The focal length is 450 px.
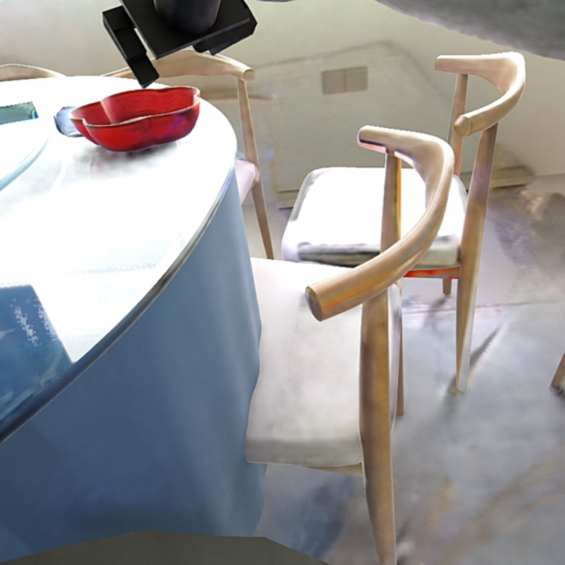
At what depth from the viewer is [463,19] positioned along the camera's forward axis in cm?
16.1

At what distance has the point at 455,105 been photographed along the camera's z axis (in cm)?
110.4

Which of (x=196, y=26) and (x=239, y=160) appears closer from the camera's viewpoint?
(x=196, y=26)

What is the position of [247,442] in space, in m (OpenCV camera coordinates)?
(-0.047, 0.215, 0.610)

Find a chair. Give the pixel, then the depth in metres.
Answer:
[460,231], 0.960 metres

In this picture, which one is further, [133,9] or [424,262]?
[424,262]

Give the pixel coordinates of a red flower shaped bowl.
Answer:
[106,122]

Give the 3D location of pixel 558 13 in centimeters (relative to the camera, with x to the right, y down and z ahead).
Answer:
(7.9, -7.7, 13.0)

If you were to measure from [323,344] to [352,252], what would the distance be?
270 mm

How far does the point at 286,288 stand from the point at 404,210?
37.0 centimetres

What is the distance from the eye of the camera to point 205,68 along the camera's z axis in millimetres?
1360

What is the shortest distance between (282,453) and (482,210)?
57.7 cm

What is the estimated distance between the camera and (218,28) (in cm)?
42.4

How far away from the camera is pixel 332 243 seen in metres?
0.97

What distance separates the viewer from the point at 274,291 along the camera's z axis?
873mm

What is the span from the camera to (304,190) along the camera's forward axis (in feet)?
3.94

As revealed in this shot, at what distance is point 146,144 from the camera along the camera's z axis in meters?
0.59

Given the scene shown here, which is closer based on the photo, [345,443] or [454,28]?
[454,28]

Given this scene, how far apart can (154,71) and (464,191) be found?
34.97 inches
